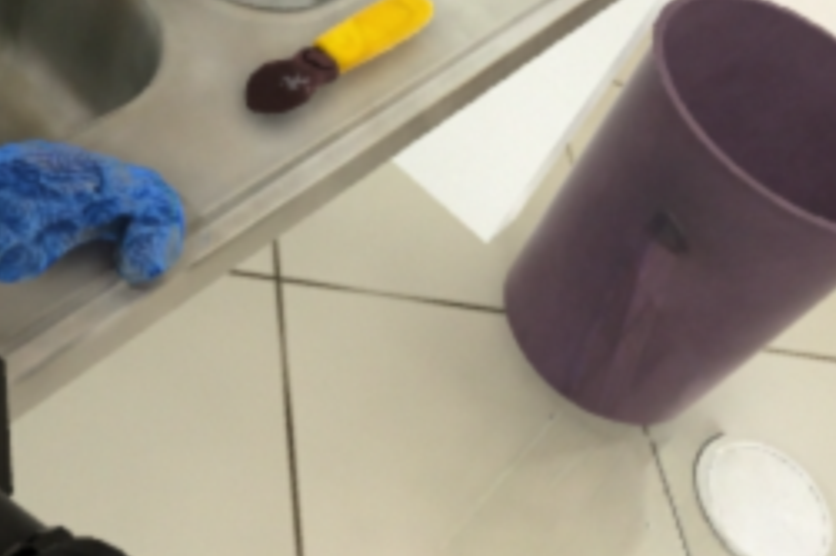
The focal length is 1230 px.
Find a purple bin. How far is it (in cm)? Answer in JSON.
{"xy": [741, 224], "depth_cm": 150.0}
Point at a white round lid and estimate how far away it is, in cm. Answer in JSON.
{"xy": [771, 501], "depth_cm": 188.0}
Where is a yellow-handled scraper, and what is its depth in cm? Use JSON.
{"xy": [301, 84], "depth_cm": 76.6}
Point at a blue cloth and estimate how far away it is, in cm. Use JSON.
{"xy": [38, 184], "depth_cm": 62.6}
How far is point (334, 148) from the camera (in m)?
0.75
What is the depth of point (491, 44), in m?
0.87
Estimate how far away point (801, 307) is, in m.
1.64
